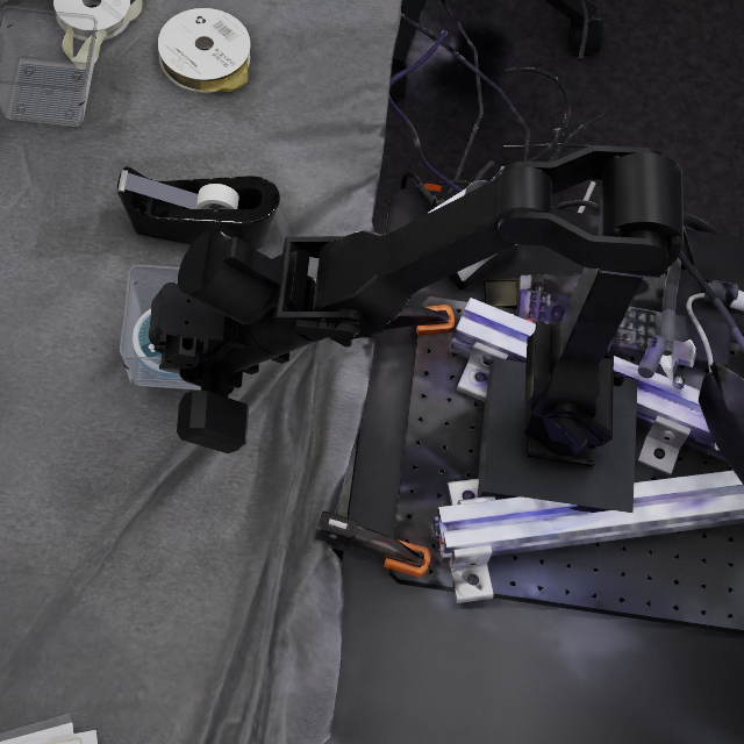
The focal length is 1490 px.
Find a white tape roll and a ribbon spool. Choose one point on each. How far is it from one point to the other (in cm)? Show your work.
White tape roll: at (223, 198), depth ≈ 147.6 cm
Ribbon spool: at (224, 71), depth ≈ 160.2 cm
Offset in the image plane ≈ 15.1 cm
Depth offset = 160.2 - 147.6 = 12.6 cm
Distance = √(offset in the image plane² + depth offset²) = √(15.1² + 12.6²) = 19.7 cm
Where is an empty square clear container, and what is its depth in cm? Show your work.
Position in the image: (62, 55)
Opposite edges: (38, 121), (50, 10)
Apparent size = √((50 - 38)² + (121 - 10)²) = 112 px
Real size ≈ 11.5 cm
Distance from the camera = focal length · real size / apparent size = 1490 · 11.5 / 112 = 153.0 cm
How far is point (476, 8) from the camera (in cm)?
265.0
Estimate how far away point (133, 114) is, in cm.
158.9
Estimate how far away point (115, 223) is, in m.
1.53
